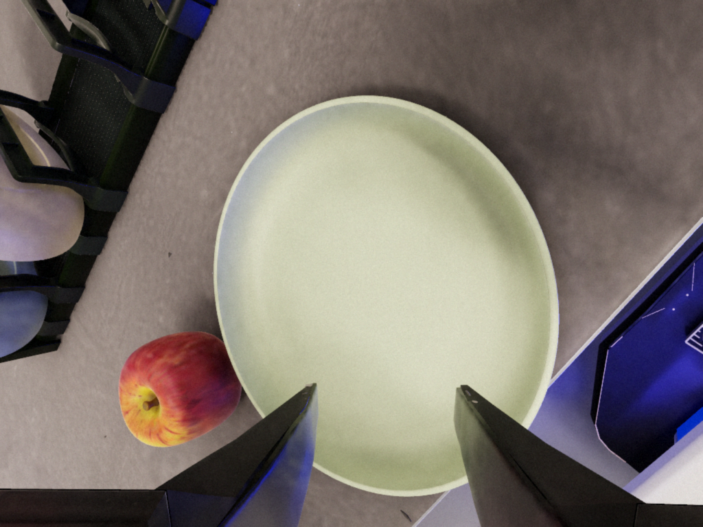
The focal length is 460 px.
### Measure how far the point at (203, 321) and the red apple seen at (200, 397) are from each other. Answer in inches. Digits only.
3

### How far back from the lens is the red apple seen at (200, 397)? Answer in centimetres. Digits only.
27

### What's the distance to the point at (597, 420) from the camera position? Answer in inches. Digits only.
29

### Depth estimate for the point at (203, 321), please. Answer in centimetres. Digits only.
33

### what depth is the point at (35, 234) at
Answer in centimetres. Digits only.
30

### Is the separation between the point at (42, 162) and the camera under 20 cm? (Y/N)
N

